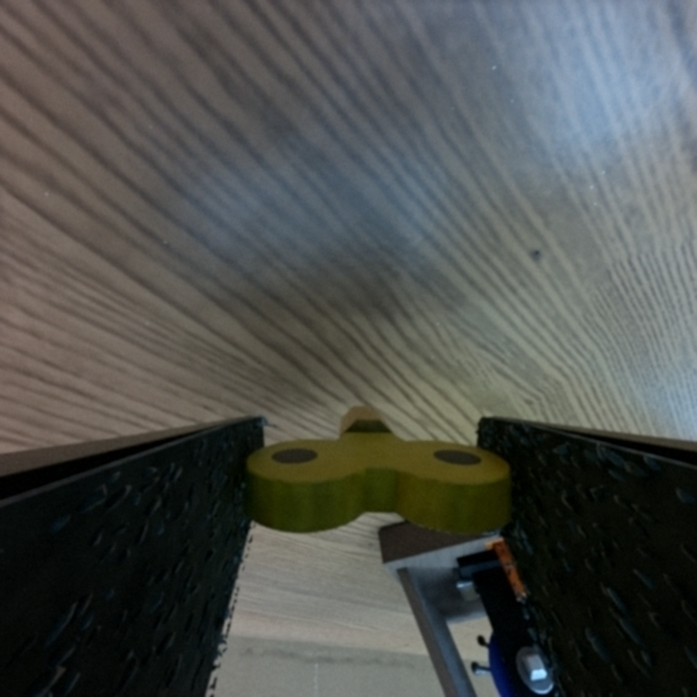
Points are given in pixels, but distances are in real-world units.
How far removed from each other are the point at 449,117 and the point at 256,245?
0.070m

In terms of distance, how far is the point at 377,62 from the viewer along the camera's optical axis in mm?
74

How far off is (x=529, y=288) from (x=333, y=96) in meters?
0.097

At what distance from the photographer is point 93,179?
8.3cm

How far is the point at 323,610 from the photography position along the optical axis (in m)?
0.327

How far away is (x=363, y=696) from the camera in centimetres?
41.1

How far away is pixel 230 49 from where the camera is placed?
0.232ft

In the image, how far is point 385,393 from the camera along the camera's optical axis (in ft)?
0.465

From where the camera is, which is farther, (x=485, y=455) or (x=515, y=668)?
(x=515, y=668)

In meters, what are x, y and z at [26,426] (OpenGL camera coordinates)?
(-0.151, -0.036, -0.133)

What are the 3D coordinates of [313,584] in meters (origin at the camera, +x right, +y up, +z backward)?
(-0.034, -0.230, -0.278)

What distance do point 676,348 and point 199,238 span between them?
0.727 ft

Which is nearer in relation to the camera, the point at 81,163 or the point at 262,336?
the point at 81,163

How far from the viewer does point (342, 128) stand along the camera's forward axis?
8.1 centimetres

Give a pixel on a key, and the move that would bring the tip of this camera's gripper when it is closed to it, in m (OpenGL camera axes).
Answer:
(378, 465), offset (0.000, 0.002, 0.020)

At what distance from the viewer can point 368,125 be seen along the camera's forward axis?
0.082 m

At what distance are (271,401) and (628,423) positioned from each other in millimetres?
213

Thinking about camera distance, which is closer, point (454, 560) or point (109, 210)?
point (109, 210)
